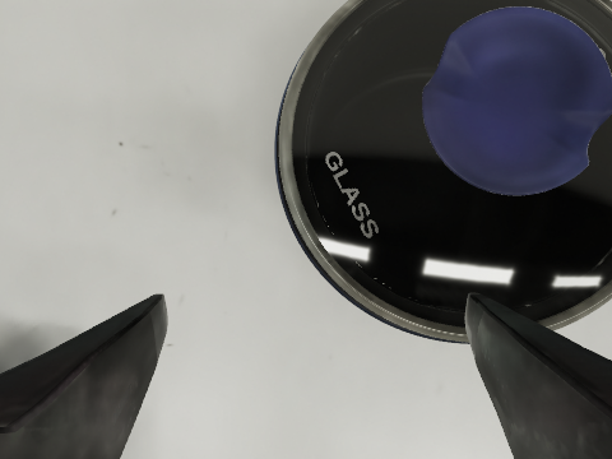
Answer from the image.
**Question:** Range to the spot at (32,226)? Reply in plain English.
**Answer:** In this image, the depth of the spot at (32,226) is roughly 0.289 m.

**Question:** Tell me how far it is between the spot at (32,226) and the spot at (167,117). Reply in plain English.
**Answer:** distance from the spot at (32,226) to the spot at (167,117) is roughly 0.117 m

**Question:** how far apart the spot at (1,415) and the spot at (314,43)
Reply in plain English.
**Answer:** The 3D distance between the spot at (1,415) and the spot at (314,43) comes to 0.172 m.

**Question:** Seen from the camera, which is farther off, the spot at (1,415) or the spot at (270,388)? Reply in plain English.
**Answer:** Of the spot at (1,415) and the spot at (270,388), the more distant from the viewpoint is the spot at (270,388).

